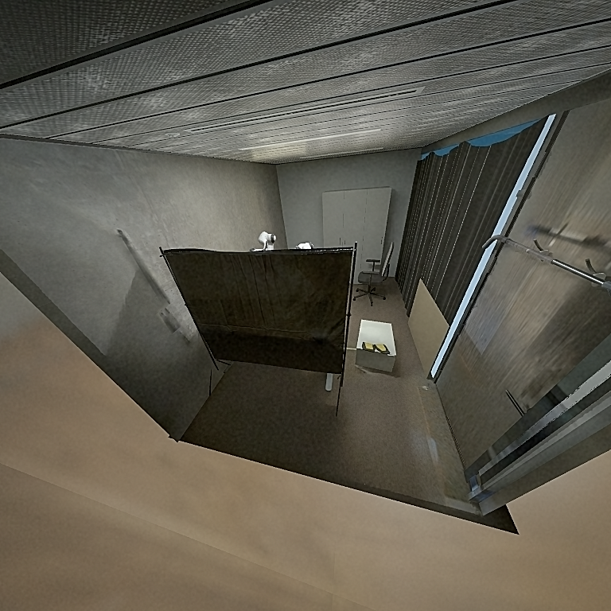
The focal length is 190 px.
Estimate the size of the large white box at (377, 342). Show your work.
Real span ≈ 66.3 cm
Opposite edges: (373, 368), (381, 322)
Span in the image = √((381 - 373)² + (368 - 322)²) = 47 px
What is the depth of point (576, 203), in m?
0.929
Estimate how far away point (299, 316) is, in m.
1.720
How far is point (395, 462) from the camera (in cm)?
169.0
